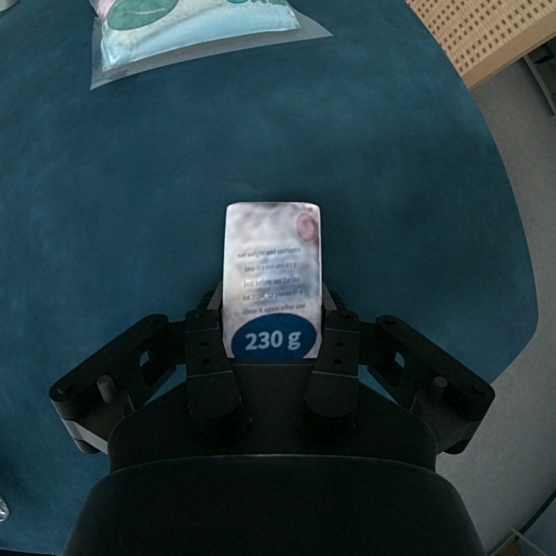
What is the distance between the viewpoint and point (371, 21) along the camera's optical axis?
0.18 metres

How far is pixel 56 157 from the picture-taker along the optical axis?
0.14 metres

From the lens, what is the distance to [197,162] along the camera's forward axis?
160mm

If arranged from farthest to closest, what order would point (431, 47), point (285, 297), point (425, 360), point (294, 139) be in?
point (431, 47) > point (294, 139) > point (285, 297) > point (425, 360)

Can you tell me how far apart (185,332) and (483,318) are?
235 mm

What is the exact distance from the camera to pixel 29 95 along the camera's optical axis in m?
0.13

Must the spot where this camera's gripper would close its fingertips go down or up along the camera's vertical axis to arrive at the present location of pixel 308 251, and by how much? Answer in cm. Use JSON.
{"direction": "up", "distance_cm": 2.4}

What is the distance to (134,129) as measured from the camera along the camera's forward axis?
15.2cm

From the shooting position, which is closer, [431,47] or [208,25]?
[208,25]

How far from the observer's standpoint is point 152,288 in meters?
0.16

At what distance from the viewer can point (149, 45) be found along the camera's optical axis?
0.446 ft

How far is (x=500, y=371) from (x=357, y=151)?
0.24 m

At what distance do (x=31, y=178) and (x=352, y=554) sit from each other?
234 millimetres

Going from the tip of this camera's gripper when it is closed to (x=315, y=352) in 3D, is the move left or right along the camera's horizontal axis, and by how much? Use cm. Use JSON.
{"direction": "right", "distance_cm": 2.0}

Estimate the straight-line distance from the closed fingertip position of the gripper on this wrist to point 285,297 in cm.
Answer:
3.4

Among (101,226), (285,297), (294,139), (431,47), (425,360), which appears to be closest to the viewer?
(425,360)

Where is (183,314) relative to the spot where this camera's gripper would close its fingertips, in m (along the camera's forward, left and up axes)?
(0.005, 0.051, -0.008)

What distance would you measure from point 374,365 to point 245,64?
204mm

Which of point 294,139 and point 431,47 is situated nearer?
point 294,139

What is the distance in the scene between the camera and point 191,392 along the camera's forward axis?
61mm

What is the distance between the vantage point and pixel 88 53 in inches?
5.57

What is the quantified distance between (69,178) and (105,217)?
4.1 cm

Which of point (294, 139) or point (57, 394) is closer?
point (57, 394)

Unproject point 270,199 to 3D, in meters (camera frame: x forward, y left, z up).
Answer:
(0.168, 0.005, 0.047)

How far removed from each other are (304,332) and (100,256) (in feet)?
0.41

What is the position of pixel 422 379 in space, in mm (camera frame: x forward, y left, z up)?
(84, -48, -34)

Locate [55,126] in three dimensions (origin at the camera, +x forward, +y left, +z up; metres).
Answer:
(0.140, 0.157, 0.107)
